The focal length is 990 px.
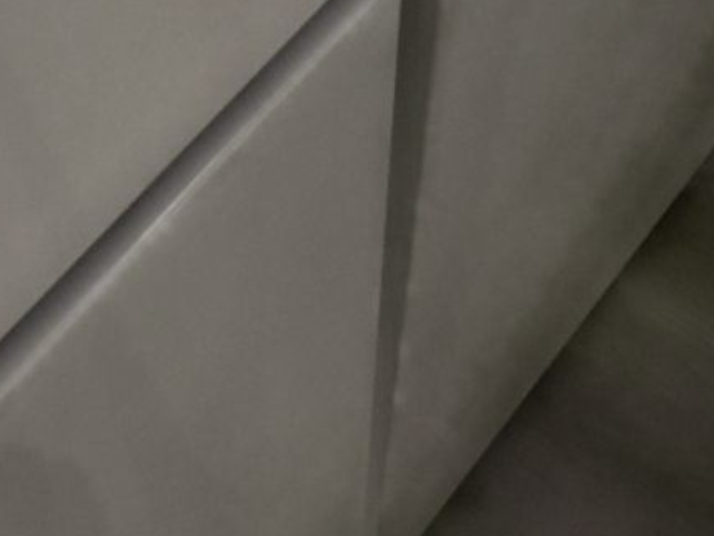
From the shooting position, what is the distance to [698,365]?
762 millimetres

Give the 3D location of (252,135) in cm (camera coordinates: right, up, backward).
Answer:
(-0.9, 1.2, -8.6)

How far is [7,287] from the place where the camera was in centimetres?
6.9

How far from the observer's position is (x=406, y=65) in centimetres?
11.6

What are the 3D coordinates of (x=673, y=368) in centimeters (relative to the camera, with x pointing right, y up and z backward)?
(23.7, -7.6, -76.1)

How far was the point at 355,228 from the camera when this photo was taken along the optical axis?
0.13 m

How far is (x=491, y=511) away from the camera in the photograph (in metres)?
0.71

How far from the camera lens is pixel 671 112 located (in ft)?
1.15

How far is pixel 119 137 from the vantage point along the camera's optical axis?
0.07 metres

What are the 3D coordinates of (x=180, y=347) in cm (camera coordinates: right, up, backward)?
(-1.8, -0.8, -10.1)

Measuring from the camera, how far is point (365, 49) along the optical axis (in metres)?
0.10

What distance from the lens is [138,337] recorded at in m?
0.09
